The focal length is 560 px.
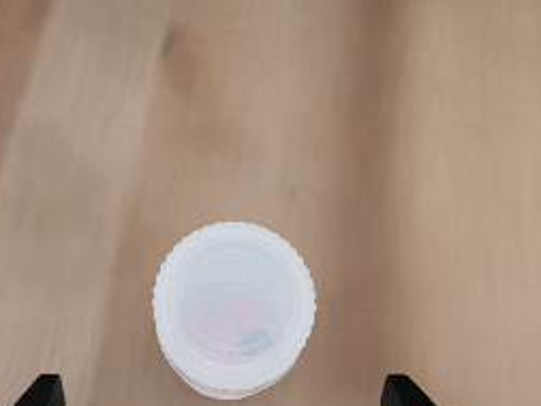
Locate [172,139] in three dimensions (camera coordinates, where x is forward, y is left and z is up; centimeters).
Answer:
(18.2, 3.3, 2.1)

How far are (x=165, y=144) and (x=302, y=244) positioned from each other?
5.6 cm

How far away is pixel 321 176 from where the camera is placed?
0.183 meters

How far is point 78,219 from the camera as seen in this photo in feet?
0.557

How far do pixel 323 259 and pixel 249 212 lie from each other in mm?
27

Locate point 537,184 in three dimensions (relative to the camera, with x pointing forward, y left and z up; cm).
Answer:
(18.9, -8.5, 0.6)

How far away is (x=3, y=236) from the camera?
0.165 metres

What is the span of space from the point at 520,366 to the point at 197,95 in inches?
5.07

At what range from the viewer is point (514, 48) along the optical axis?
0.208m

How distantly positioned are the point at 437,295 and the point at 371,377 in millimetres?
32

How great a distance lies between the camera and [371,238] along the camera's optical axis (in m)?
0.177

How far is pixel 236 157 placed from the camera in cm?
18.2

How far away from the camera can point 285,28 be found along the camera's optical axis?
202 mm

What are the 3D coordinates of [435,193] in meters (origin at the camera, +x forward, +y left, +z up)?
(0.185, -0.052, 0.003)

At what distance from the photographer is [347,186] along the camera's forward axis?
18.2 cm

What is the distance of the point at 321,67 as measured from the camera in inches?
7.78
